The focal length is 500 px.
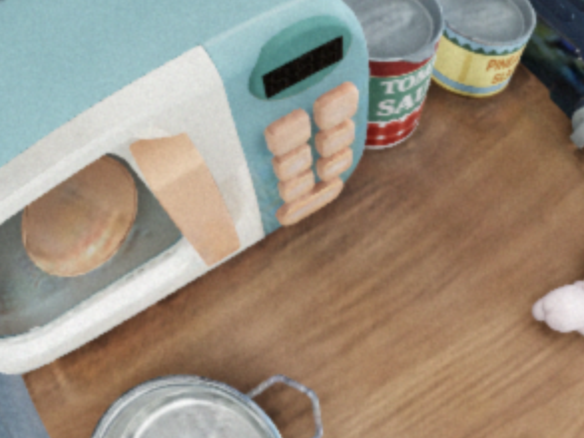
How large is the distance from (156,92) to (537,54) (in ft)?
0.885

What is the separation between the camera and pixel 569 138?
294mm

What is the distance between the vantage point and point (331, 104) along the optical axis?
0.608ft

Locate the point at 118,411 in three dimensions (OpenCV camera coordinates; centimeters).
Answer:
(-8.4, 9.2, 21.9)

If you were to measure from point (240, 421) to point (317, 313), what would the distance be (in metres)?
0.070

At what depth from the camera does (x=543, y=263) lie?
0.263 m

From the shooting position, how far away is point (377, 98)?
0.252m

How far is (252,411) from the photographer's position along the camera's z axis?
0.216 metres

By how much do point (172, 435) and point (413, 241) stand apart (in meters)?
0.168

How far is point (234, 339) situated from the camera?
0.259m

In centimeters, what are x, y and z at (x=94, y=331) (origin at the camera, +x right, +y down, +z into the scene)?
(-10.5, 5.9, 24.6)

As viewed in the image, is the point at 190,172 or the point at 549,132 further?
the point at 549,132

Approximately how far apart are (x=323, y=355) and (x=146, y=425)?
0.102 metres

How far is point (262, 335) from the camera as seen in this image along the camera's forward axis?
0.259 meters

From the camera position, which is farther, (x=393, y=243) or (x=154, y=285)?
(x=393, y=243)

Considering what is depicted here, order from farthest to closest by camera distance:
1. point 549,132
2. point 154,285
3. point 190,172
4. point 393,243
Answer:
point 549,132
point 393,243
point 154,285
point 190,172

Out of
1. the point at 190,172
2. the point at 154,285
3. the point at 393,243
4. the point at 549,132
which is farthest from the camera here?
the point at 549,132

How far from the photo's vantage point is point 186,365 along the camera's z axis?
0.255 m

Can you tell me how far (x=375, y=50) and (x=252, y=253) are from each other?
12.8cm

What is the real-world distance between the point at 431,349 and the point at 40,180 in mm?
203

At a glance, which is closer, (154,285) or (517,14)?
(154,285)

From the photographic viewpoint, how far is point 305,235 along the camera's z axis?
0.916ft

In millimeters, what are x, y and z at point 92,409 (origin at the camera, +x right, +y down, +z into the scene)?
(-111, 104, 247)
